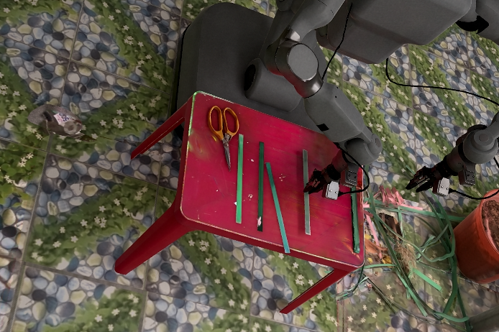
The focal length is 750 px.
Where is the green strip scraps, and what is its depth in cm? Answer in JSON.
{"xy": [372, 210], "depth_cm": 305.7}
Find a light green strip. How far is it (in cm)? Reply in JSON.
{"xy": [239, 175], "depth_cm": 225.3}
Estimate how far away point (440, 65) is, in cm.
381.4
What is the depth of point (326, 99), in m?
1.951
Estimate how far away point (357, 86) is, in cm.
344.2
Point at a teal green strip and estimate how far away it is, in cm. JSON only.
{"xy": [280, 216], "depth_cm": 226.4}
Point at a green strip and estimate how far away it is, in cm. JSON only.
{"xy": [262, 145], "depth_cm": 234.5}
